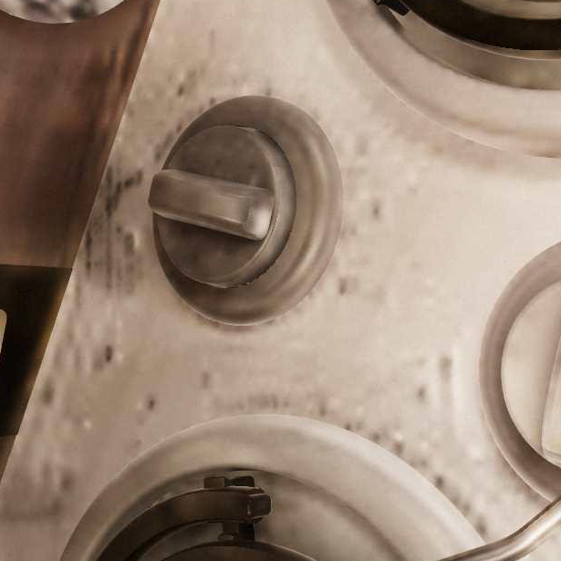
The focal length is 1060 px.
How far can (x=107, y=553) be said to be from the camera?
244 millimetres

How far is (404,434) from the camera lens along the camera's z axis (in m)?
0.222

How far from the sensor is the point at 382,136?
0.231 meters

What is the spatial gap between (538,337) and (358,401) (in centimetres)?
5.0

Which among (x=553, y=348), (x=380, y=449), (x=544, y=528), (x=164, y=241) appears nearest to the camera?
(x=544, y=528)

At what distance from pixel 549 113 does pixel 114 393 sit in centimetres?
13.3

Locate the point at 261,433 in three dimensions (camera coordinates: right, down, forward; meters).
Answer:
(-0.004, 0.033, 0.231)

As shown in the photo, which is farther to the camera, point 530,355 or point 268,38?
point 268,38

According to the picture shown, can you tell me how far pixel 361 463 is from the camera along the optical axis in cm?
21.7

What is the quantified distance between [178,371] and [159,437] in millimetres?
17

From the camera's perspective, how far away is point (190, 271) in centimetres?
24.4

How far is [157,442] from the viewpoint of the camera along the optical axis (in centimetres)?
26.2

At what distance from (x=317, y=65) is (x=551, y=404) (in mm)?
101

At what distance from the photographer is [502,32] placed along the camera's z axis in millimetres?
195

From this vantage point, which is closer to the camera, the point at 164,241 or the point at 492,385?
the point at 492,385

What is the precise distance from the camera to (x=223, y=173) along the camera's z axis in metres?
0.241

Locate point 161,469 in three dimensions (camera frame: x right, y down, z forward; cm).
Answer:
(-2.7, 4.3, 24.5)

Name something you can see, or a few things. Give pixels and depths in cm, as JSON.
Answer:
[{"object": "stove knob", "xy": [244, 203], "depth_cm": 22.8}]
